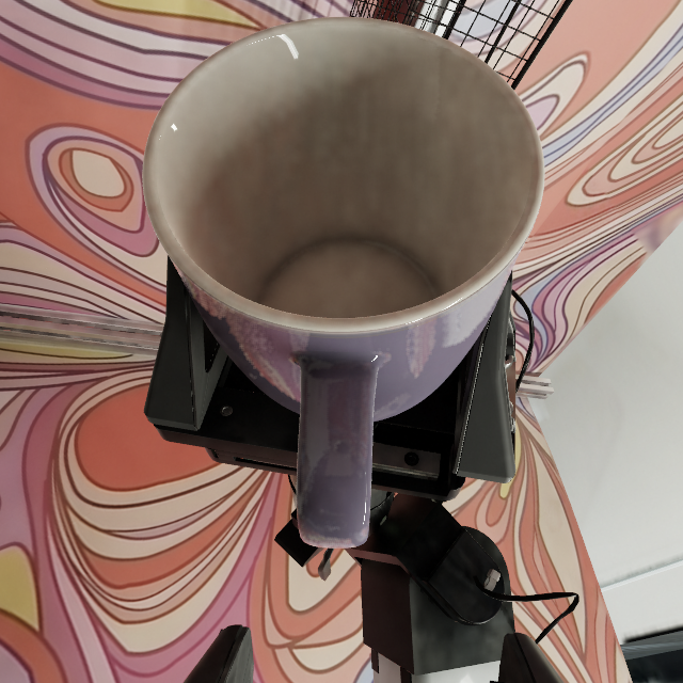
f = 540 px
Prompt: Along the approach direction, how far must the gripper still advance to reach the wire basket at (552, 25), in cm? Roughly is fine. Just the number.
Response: 30

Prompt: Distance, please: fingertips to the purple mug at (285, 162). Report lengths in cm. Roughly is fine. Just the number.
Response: 14

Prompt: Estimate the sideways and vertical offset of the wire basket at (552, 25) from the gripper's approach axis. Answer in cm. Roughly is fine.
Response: right: 10, up: 12

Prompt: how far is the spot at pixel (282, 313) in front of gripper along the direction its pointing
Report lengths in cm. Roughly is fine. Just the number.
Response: 3

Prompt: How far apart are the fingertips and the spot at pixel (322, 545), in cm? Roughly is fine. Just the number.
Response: 3

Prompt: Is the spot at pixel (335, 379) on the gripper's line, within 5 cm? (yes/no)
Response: Yes.

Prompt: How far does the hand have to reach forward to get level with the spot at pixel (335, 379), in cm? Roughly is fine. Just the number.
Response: 3

